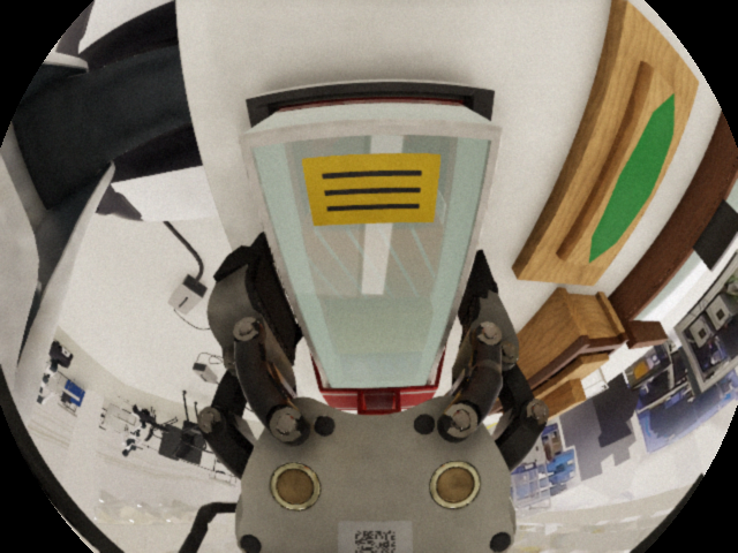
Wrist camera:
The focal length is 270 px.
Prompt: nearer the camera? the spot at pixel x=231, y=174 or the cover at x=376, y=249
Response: The cover at x=376, y=249

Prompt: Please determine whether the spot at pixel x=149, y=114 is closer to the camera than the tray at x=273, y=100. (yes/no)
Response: No

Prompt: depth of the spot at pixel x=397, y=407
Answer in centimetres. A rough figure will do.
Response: 13 centimeters

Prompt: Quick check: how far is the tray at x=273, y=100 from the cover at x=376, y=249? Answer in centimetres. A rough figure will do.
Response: 6 centimeters

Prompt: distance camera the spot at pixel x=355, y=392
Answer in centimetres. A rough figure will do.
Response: 13 centimeters

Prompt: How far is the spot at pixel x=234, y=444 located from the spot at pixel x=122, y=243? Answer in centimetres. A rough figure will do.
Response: 154 centimeters

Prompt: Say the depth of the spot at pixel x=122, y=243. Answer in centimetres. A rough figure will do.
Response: 97 centimeters

